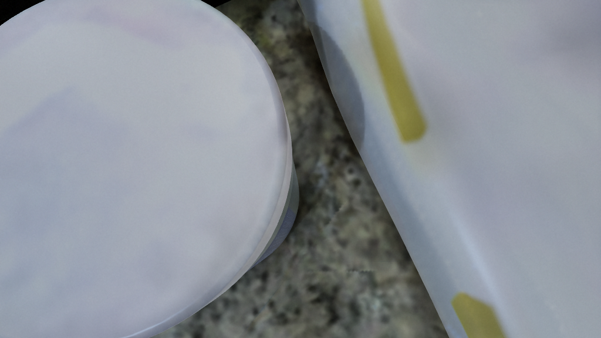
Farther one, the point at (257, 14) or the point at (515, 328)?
The point at (257, 14) sits farther back.
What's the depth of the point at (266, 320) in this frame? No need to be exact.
The point at (266, 320) sits about 0.12 m away.
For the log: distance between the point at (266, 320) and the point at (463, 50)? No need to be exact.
~0.12 m
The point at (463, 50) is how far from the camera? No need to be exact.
Estimated at 0.08 m.
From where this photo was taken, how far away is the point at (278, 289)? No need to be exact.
I'd say 0.12 m.
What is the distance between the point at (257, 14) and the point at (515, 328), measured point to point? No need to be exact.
Around 0.16 m, point to point.
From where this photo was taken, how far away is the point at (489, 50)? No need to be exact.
It's about 0.08 m away.
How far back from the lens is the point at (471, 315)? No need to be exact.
0.07 m, roughly.
